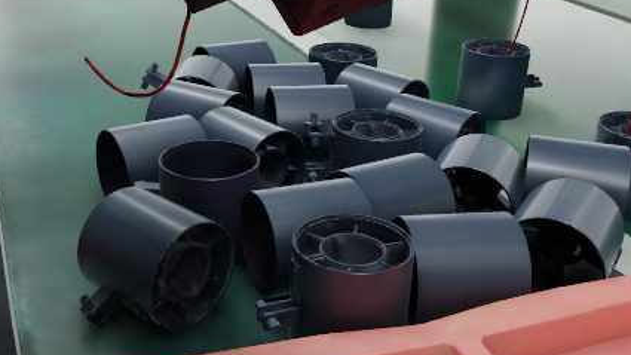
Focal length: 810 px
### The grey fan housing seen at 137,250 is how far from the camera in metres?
0.354 metres

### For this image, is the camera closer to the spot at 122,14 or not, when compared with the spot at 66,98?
no

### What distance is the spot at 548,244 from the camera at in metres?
0.419 metres

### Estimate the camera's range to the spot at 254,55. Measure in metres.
0.625 metres

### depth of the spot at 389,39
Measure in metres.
0.869 metres

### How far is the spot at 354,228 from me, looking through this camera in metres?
0.377 metres

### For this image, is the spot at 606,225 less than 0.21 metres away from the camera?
no

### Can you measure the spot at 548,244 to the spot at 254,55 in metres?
0.294 metres

